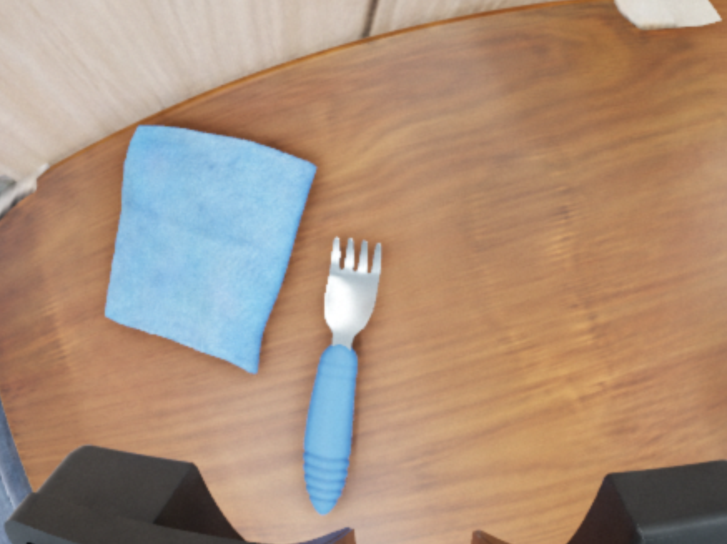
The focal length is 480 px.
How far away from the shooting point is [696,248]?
0.211 meters

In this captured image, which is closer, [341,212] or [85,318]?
[341,212]

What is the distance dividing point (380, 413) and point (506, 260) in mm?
99

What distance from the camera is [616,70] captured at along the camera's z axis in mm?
223

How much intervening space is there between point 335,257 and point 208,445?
126 millimetres

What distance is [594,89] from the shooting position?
22.4 centimetres

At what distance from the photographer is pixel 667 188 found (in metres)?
0.215

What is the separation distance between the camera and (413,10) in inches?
9.16

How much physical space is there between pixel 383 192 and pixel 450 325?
0.074 meters

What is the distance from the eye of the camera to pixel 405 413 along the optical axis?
22.9 cm

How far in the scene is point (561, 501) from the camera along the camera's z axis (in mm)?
214

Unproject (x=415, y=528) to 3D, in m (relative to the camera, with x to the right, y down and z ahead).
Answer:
(0.025, 0.135, 0.225)

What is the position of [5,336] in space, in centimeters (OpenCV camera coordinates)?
(-25.6, 4.2, 27.3)

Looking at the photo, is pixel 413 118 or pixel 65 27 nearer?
pixel 65 27

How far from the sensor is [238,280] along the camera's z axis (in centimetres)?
23.7

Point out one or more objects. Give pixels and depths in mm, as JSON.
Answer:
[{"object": "blue cloth", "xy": [205, 252], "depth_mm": 241}, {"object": "blue-handled fork", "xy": [330, 443], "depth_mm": 219}]

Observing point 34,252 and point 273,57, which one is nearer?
point 273,57

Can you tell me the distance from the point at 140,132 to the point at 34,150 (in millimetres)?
87
